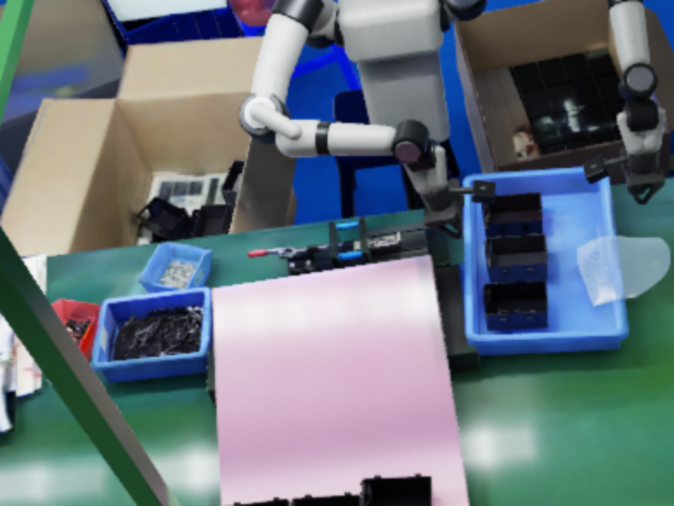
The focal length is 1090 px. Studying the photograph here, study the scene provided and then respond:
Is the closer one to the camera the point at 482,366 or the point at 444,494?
the point at 444,494

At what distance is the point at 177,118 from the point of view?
3.046 m

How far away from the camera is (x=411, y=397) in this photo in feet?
6.707

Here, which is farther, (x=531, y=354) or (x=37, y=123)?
(x=37, y=123)

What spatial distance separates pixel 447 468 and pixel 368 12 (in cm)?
87.7

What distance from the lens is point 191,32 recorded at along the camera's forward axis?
3629 mm

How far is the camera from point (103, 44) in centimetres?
363.3

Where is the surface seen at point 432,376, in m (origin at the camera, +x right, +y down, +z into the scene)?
(0.179, 0.233, 2.055)

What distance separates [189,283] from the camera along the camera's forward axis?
7.615ft

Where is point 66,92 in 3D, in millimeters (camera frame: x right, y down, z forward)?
(-867, -514, 3505)

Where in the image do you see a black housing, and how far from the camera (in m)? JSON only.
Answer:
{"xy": [167, 214], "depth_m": 3.056}

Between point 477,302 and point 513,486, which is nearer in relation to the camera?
point 513,486

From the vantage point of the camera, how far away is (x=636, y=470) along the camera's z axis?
76.66 inches

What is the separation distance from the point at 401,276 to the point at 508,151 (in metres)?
1.249

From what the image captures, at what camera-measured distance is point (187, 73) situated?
3016 mm

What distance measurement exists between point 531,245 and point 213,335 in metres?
0.679

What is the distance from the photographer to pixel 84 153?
2.890m

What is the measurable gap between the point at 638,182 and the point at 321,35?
2.259ft

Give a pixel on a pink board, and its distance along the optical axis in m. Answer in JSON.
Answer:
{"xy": [338, 387], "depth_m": 2.077}
